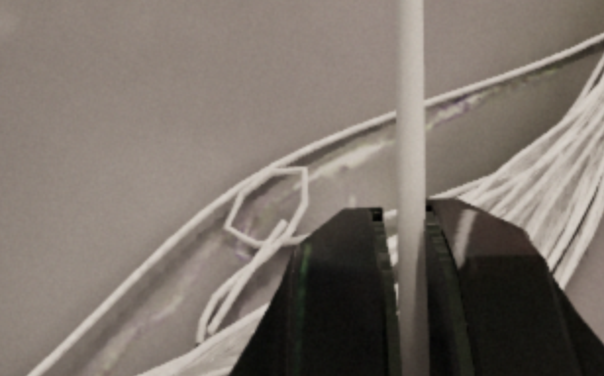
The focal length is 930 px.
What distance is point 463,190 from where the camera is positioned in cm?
40.3

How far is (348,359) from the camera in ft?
0.22

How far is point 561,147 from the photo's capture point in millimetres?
391

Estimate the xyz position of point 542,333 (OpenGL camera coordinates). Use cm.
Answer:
(1.8, -1.1, -6.7)

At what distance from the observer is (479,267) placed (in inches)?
2.91

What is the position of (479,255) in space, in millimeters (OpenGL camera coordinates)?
(15, -6, -76)

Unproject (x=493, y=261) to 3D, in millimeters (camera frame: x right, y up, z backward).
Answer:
(16, -6, -74)

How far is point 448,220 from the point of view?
9.1 centimetres

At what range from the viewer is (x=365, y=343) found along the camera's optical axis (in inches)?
2.70

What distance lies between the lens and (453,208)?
3.83 inches

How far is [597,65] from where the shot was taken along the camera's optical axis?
469 millimetres

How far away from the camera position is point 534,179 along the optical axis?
389mm
